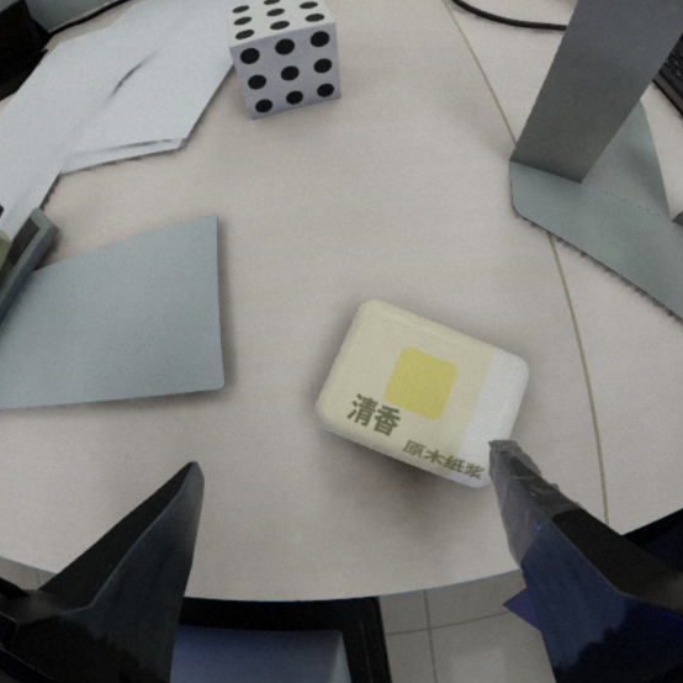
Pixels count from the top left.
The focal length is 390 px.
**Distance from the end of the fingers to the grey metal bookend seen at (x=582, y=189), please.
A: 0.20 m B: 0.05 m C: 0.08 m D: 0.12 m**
A

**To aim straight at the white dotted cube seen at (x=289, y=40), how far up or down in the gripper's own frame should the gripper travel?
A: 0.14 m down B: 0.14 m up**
B

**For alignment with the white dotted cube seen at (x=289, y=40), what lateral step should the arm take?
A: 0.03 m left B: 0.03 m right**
A

